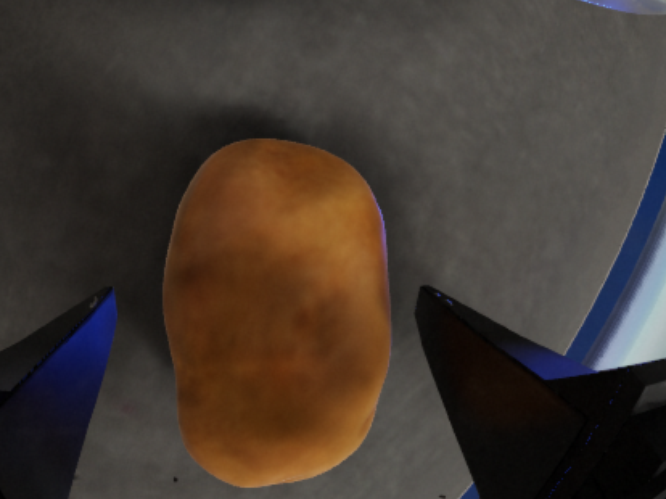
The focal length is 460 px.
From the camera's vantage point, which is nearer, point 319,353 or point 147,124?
point 319,353

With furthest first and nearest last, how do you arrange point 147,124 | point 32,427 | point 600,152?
point 600,152 > point 147,124 > point 32,427

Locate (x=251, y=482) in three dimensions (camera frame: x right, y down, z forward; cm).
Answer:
(-1.7, 5.6, 10.1)

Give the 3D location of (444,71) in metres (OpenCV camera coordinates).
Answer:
(0.040, -0.059, 0.148)

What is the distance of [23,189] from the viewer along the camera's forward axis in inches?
4.85

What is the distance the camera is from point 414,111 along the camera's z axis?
14.8 centimetres

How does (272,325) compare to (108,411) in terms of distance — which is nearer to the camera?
(272,325)

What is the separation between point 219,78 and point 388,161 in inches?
2.36

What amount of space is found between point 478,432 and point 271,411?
0.169 feet

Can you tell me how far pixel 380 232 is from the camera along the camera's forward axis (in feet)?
0.336

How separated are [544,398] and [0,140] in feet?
0.548

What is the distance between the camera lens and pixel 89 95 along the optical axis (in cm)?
12.3

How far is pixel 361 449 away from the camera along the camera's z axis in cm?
16.6

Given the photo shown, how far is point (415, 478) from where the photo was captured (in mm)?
175

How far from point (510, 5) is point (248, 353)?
0.500 feet

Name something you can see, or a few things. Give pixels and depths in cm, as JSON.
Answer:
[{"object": "orange brown potato", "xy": [271, 383], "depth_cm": 9.1}]

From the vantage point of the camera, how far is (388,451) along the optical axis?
0.554 ft

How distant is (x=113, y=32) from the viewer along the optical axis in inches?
4.79
